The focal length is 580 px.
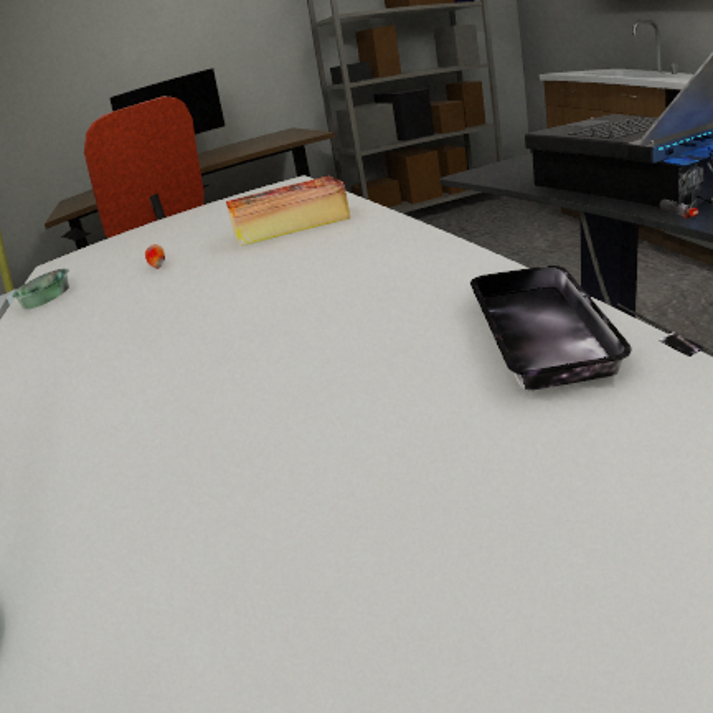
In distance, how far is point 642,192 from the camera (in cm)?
97.3

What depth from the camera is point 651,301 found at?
2214 millimetres

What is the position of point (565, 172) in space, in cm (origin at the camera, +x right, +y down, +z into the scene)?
(41.8, -38.3, 110.4)

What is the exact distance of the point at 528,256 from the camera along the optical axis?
9.332ft

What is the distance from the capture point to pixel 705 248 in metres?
2.417

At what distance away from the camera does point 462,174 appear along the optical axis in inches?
54.86

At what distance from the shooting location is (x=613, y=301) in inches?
54.35

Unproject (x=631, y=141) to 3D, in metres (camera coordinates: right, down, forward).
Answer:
(0.497, -0.409, 0.949)

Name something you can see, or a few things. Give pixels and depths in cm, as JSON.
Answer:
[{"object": "yellow red block", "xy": [254, 202], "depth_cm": 108.7}, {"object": "black tray", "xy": [547, 350], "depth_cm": 56.4}, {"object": "laptop", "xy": [626, 134], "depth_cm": 100.9}]

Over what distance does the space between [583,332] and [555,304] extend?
76 millimetres

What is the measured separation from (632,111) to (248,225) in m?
2.257

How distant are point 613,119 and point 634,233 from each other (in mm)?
290

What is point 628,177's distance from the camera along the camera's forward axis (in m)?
0.986

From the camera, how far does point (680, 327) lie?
199.2cm
